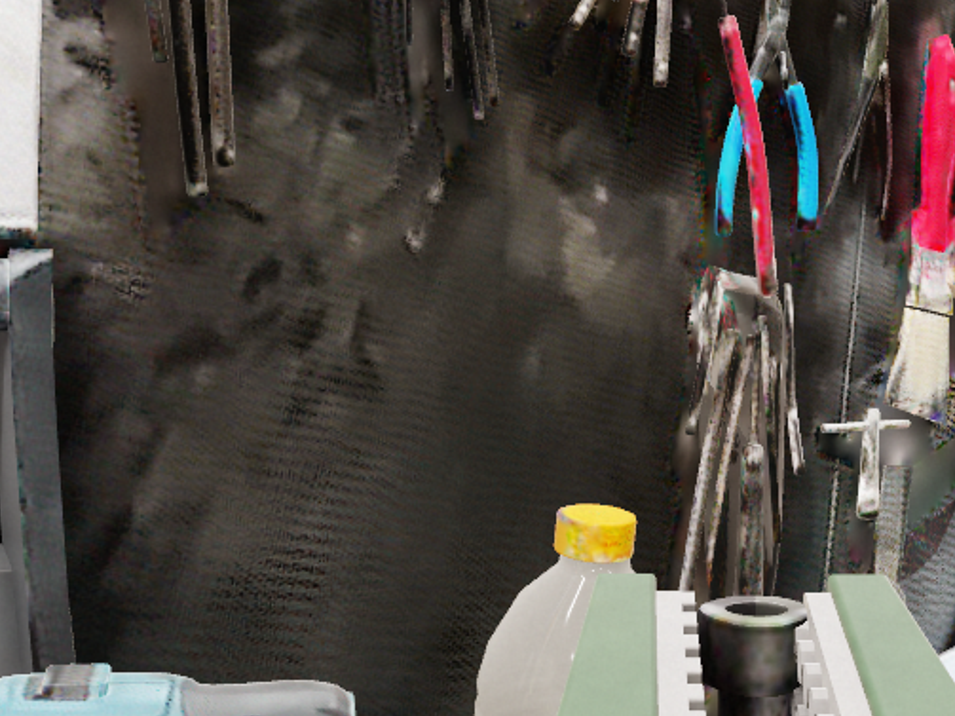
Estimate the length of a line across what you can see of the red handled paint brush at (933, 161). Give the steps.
True span ≈ 14.9 cm
Edges: (929, 309), (938, 34)
Apparent span = √((938 − 929)² + (309 − 34)²) = 275 px
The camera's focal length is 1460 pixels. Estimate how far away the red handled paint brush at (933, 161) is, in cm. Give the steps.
Depth = focal length × true span / apparent span = 1460 × 14.9 / 275 = 79.1 cm
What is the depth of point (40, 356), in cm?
52.4
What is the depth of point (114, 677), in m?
0.386
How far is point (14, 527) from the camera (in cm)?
52.0
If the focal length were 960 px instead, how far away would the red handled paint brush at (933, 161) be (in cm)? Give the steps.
Depth = focal length × true span / apparent span = 960 × 14.9 / 275 = 52.0 cm
